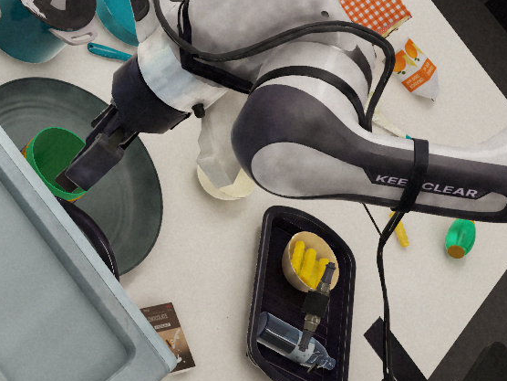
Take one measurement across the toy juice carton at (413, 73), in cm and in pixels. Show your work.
Real size ~ 5.5 cm
Opposite edges: (403, 83), (429, 59)
Size in pixels = sqrt((429 - 403)**2 + (83 - 59)**2) = 35 px
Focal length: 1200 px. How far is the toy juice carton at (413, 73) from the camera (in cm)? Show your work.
Depth = focal length * real size / size in pixels = 1200 * 5.5 / 35 = 188.6 cm
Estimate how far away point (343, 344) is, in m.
1.488
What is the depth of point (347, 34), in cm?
100.9
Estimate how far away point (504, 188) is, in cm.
96.0
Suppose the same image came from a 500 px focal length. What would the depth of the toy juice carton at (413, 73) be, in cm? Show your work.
Depth = focal length * real size / size in pixels = 500 * 5.5 / 35 = 78.6 cm
